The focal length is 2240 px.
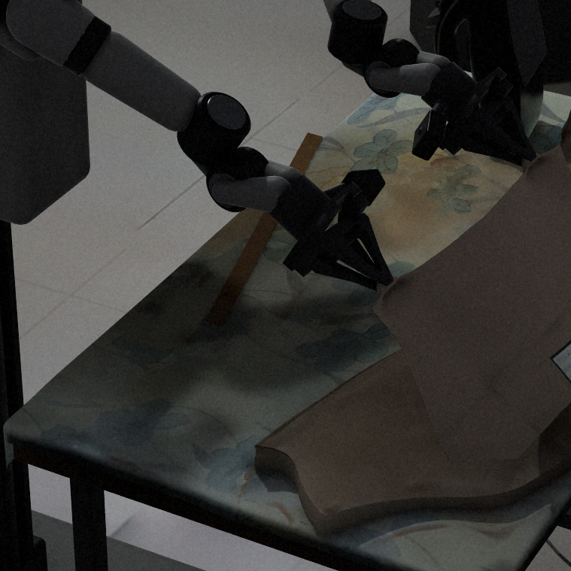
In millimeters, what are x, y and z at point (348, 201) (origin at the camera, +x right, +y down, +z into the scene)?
(67, -89, 2357)

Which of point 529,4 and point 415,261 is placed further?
point 529,4

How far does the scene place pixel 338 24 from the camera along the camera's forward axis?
2.619 meters

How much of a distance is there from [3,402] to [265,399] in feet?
2.183

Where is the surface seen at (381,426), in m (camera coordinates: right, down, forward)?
(0.108, 0.157, 2.497)

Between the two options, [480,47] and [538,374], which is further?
[480,47]

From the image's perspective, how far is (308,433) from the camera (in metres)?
2.490

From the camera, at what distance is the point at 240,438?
8.344 feet

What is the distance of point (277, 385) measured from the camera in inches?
103.67

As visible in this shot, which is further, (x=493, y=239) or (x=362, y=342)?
(x=362, y=342)

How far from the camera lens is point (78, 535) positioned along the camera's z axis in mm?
2656

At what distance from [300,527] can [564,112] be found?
1.038 m

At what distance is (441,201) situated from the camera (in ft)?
9.850

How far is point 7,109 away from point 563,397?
81.0cm

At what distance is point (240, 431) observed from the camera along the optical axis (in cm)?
255.5

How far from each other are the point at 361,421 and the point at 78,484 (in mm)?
354

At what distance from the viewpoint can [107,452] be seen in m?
2.513
